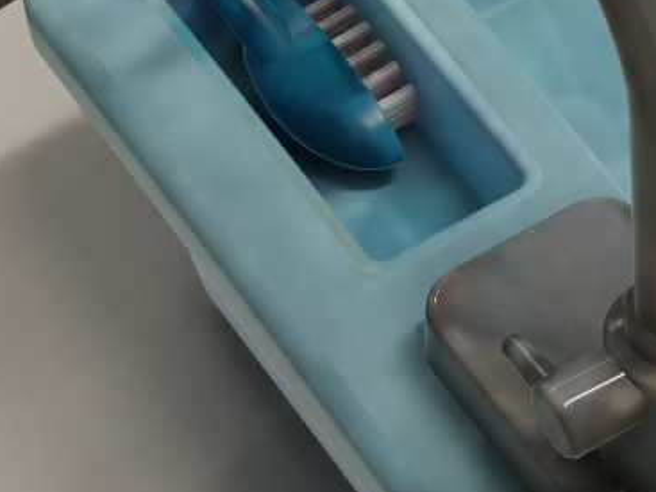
From the lens, the blue utensil at x=295, y=74 is about 88.2 cm away.
The z-distance from the camera to the surface at x=218, y=480 is 92.4 cm.
Between the surface at x=472, y=122 and the surface at x=649, y=127, the more distant from the lens is the surface at x=472, y=122.
